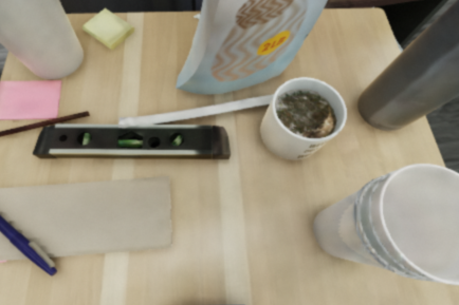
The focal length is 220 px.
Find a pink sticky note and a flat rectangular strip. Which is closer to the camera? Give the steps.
Pink sticky note: pixel (24, 99), depth ≈ 30.6 cm
Flat rectangular strip: pixel (37, 212), depth ≈ 25.8 cm
Comparison: 25.8 < 30.6
Closer to the camera: flat rectangular strip
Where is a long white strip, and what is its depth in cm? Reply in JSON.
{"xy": [180, 115], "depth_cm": 28.5}
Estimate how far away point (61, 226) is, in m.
0.253
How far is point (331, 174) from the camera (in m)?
0.278
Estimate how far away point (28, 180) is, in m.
0.273
